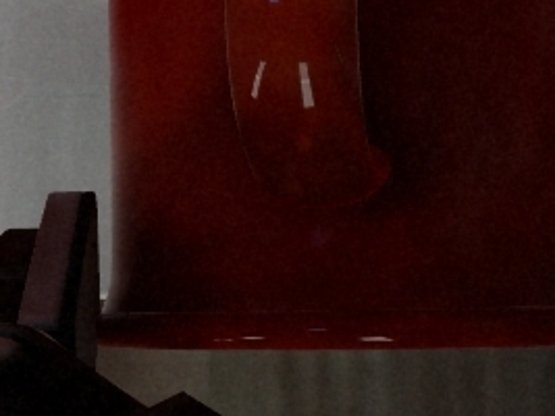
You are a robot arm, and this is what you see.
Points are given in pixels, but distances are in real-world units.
The distance separating the spot at (x=464, y=105) and the spot at (x=485, y=383) is roughly 231 millimeters.
The distance between the lens and the spot at (x=316, y=92) is 109 millimeters.
Measured from the camera, the spot at (x=464, y=105) is 136 millimeters away.
Of the spot at (x=485, y=383) and the spot at (x=171, y=5), nearest the camera position is the spot at (x=171, y=5).
The distance from the camera to the spot at (x=381, y=277) is 133 millimeters.
Looking through the camera, the spot at (x=292, y=223) is about 136 millimeters away.
